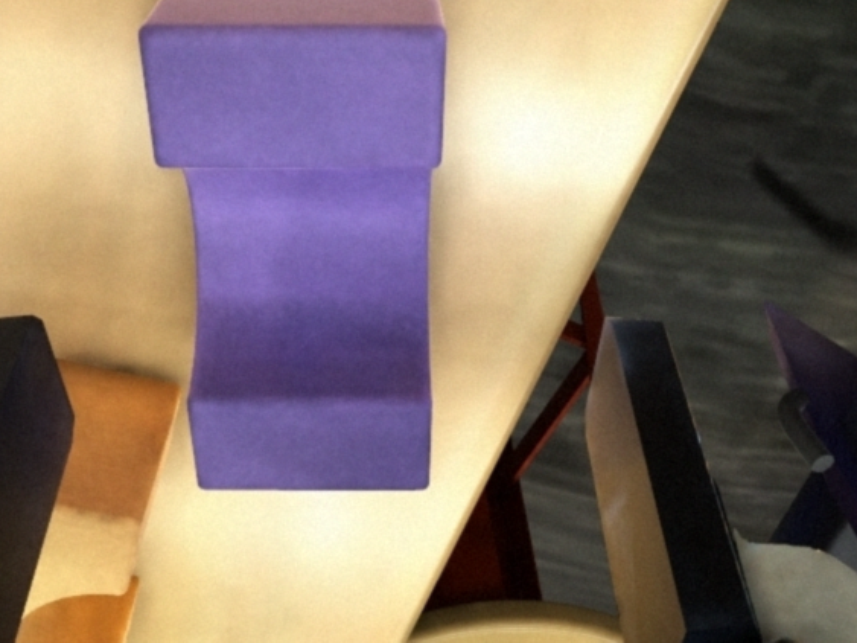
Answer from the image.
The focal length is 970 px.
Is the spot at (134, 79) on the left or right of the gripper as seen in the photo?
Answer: left
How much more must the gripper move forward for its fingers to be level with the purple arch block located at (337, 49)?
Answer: approx. 0.023 m
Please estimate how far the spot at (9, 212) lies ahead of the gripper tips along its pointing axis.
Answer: approx. 0.052 m
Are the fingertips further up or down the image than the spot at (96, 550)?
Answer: up
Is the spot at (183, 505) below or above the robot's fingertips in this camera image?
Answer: below
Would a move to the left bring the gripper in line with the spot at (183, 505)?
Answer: yes
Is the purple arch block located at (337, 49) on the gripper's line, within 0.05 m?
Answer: yes
